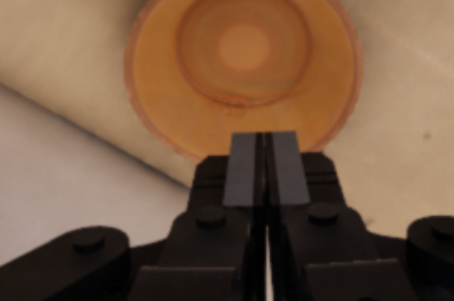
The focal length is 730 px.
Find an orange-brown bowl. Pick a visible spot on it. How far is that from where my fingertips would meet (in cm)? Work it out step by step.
Where the fingertips would meet: at (265, 187), depth ≈ 15.3 cm
Orange-brown bowl: at (238, 51), depth ≈ 26.8 cm
Forward = object depth − fingertip depth = 26.8 − 15.3 = 11.5 cm
Right of the fingertips ≈ -0.8 cm
Down from the fingertips ≈ -2.9 cm
Straight-line distance = √(forward² + right² + down²) = √(11.5² + (-0.8)² + (-2.9)²) = 11.9 cm
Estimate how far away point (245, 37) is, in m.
0.266
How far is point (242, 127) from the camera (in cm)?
27.0
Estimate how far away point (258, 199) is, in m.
0.123
